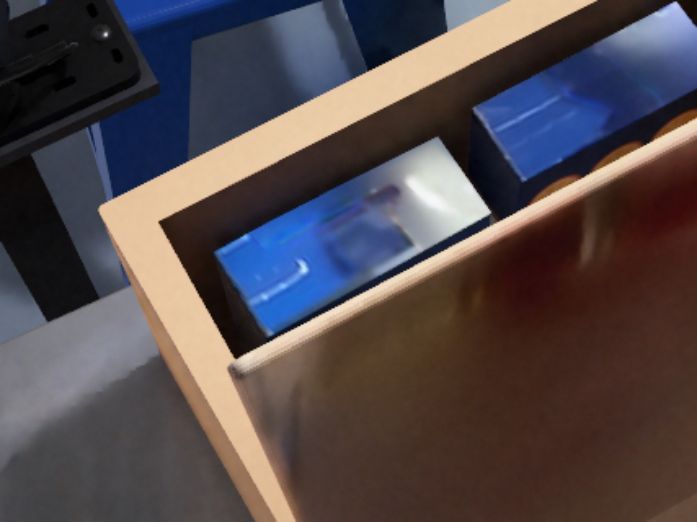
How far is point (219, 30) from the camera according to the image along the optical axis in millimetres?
1181

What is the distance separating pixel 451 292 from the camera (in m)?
0.438

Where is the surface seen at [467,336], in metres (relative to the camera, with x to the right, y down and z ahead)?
(0.034, 0.022, 0.458)

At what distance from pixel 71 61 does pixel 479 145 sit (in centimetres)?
29.3

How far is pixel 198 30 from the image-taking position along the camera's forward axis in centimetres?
117.2

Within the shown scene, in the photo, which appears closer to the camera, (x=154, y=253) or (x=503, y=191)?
(x=154, y=253)

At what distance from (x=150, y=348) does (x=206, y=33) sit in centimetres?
37.6

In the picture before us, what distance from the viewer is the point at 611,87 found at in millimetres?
734

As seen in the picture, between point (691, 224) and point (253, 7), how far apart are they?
0.738 metres

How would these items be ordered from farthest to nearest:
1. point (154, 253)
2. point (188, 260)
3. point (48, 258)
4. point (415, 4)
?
point (415, 4) > point (48, 258) > point (188, 260) > point (154, 253)

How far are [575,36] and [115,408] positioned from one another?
317mm

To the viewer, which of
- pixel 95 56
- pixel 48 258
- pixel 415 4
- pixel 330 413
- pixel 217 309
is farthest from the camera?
pixel 415 4

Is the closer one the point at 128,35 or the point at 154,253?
the point at 154,253

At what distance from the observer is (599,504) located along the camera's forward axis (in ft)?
1.922

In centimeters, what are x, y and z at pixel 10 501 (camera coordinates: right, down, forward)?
(-17.8, 12.7, 84.0)

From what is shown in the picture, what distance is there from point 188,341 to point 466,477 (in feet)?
0.587

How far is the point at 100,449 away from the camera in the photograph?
33.44 inches

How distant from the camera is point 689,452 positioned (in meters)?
0.591

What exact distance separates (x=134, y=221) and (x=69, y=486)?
0.707 feet

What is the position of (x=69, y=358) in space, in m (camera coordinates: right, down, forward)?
(-0.152, 0.053, 0.870)

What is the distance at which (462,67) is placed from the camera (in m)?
0.708

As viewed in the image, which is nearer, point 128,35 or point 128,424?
point 128,424

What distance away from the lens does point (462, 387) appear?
0.477 meters
